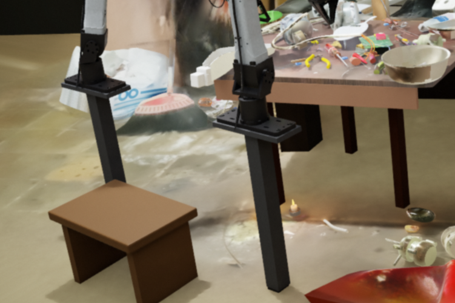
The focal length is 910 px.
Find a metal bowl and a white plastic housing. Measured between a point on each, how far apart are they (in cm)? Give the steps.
Metal bowl: pixel (411, 74), depth ≈ 219.7 cm
White plastic housing: pixel (219, 59), depth ≈ 242.1 cm
Gap in the image plane ≈ 48.9 cm
Depth gap = 242.1 - 219.7 = 22.4 cm
Distance = √(gap in the image plane² + depth gap²) = √(48.9² + 22.4²) = 53.8 cm
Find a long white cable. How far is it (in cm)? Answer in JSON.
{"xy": [272, 45], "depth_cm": 254.6}
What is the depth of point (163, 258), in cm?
225.9
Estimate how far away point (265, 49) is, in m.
2.027
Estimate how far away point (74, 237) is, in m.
2.382
